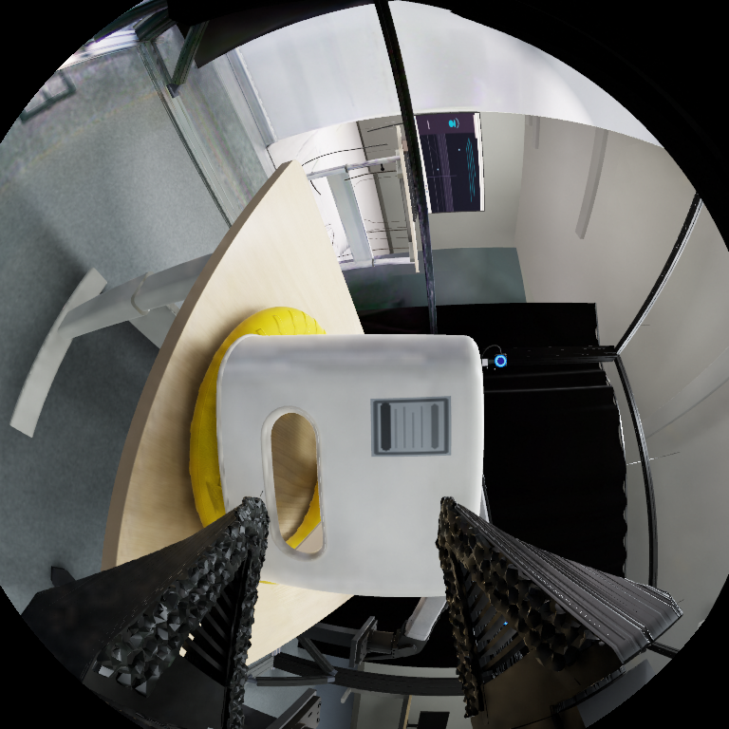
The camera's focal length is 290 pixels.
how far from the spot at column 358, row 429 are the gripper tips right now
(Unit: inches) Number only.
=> 2.1
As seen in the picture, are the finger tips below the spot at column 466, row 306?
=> yes
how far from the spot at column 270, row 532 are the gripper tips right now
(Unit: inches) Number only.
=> 3.4
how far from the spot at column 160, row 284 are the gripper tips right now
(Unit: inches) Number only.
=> 13.6
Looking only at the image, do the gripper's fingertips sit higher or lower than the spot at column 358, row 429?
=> lower
